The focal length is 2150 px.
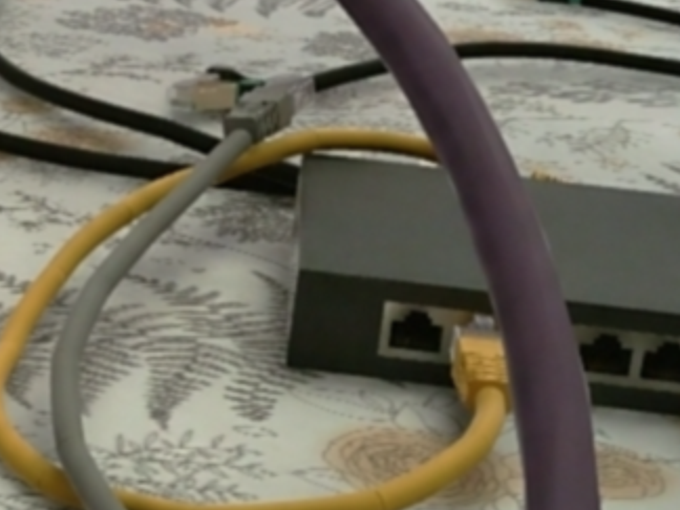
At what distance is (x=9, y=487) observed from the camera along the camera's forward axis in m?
0.429

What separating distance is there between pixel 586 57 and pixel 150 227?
0.354 m

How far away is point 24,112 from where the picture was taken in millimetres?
692

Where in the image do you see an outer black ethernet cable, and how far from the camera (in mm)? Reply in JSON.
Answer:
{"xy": [162, 168], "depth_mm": 634}

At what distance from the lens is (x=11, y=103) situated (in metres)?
0.700

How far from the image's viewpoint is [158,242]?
0.586 m

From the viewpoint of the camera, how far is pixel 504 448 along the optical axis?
0.484 metres

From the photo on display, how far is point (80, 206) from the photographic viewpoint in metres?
0.607

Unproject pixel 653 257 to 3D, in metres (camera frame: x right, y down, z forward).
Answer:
(0.076, 0.000, 0.544)

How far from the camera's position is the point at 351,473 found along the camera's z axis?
1.508 feet

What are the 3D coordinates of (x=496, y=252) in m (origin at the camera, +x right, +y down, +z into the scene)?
(0.015, 0.000, 0.210)

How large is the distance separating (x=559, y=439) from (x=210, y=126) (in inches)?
20.21

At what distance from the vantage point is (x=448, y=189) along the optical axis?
1.892 feet
